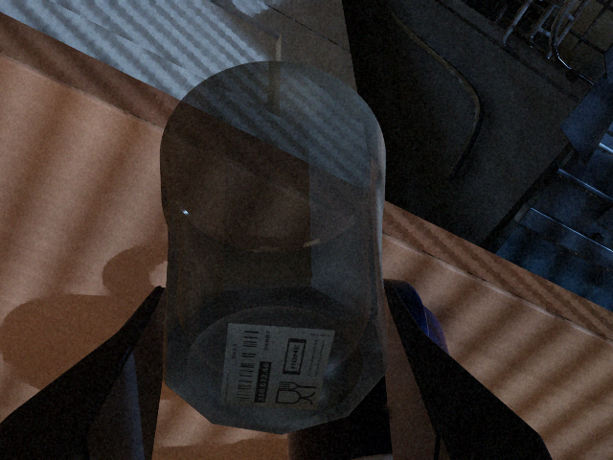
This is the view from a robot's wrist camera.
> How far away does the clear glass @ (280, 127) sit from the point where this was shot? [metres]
The distance from the camera to the clear glass @ (280, 127) is 0.212 metres.
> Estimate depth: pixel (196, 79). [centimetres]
From the lens, pixel (196, 79) is about 35.8 centimetres away.
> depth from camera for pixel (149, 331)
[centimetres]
The camera sees pixel (149, 331) at a depth of 18.7 centimetres.
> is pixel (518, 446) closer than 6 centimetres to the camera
no
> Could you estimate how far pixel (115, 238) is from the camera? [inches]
From where the picture was taken, pixel (115, 238) is about 12.4 inches away.
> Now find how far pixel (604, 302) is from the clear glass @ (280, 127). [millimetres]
distance from the clear glass @ (280, 127) to pixel (604, 302) is roughly 307 millimetres
